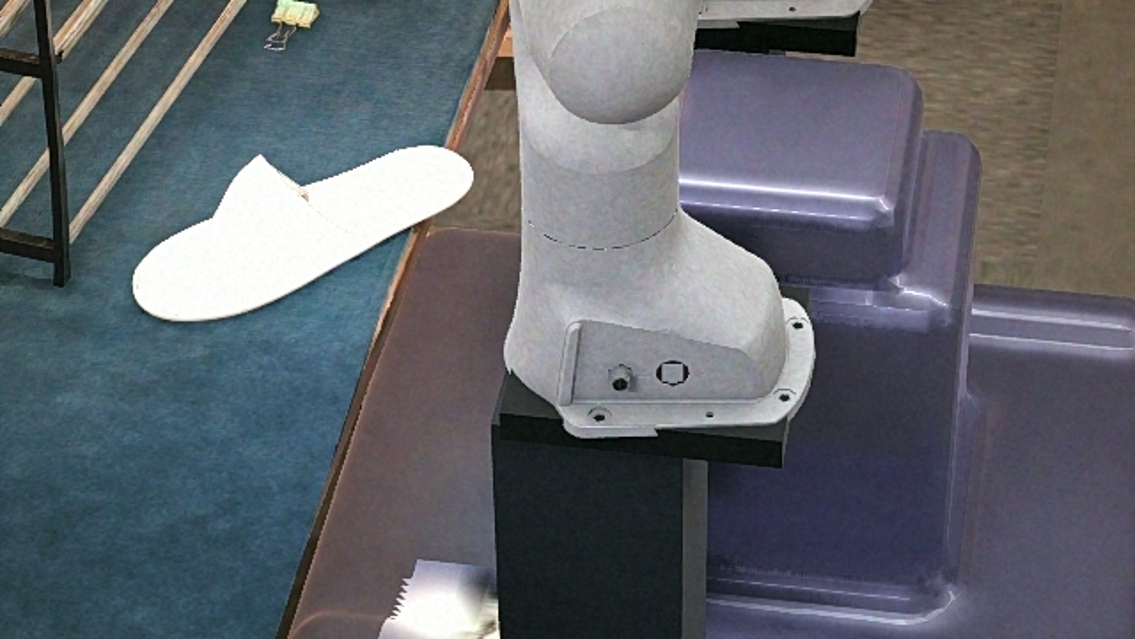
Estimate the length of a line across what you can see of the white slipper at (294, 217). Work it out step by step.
Physical span ≈ 10.5 cm
Endpoints: (262, 156), (325, 273)
Apparent span = √((325 - 262)² + (273 - 156)²) = 133 px
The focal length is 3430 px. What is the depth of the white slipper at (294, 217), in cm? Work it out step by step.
Depth = focal length · physical span / apparent span = 3430 · 10.5 / 133 = 270.8 cm
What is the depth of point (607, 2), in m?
2.168
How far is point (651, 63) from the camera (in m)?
2.176
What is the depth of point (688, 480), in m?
2.510
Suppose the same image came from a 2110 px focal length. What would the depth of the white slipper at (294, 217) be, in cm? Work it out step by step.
Depth = focal length · physical span / apparent span = 2110 · 10.5 / 133 = 166.6 cm
